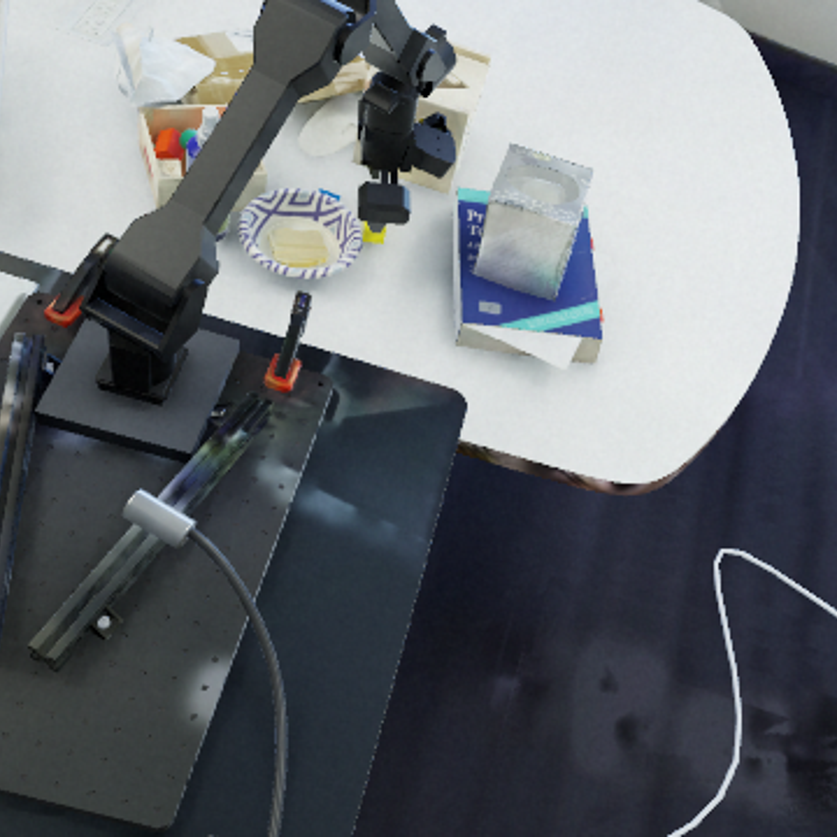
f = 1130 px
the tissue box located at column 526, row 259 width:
0.11 m
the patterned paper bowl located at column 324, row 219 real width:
0.15 m
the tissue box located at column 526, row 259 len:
0.17 m
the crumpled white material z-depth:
1.44 m
